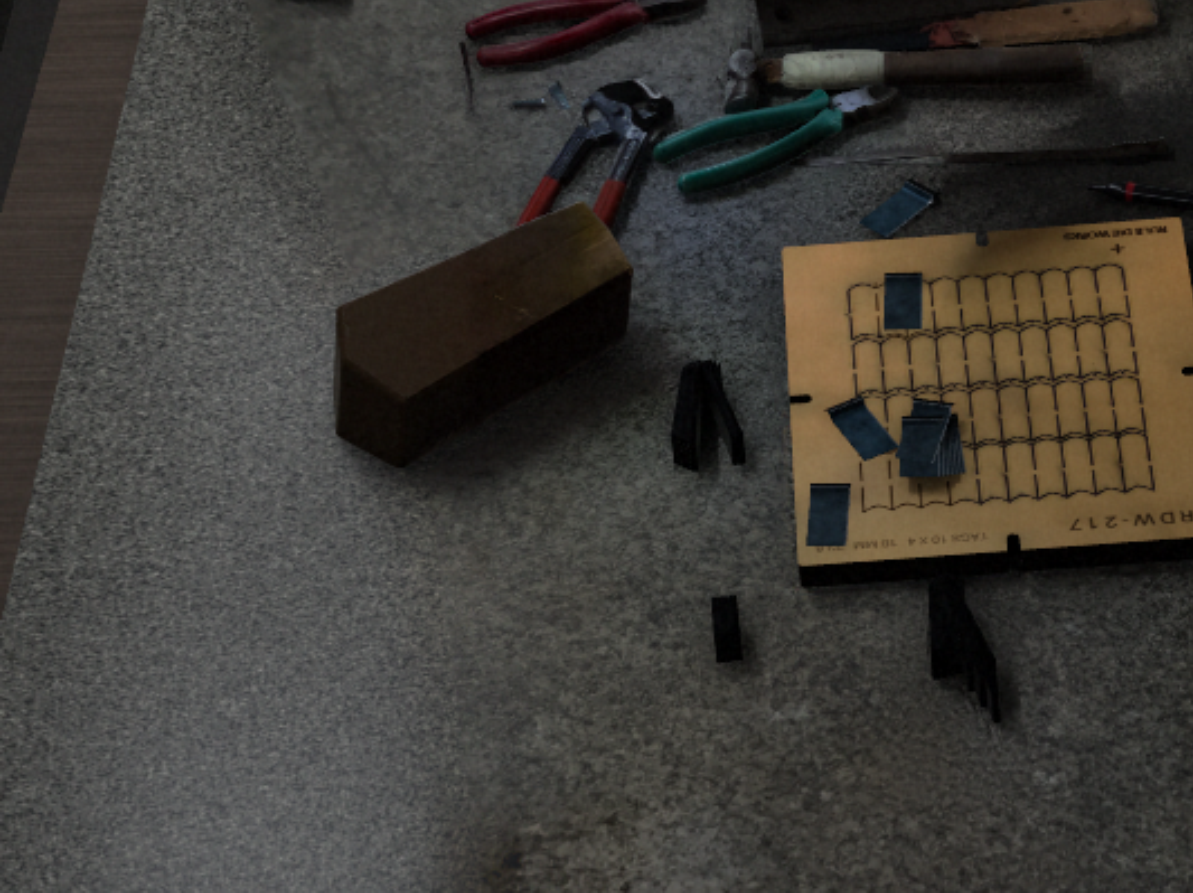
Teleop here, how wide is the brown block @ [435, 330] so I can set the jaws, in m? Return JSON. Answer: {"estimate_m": 0.10}
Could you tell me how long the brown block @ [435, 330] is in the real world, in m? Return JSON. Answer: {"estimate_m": 0.20}
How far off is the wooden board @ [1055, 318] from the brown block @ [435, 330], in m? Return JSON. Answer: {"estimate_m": 0.38}
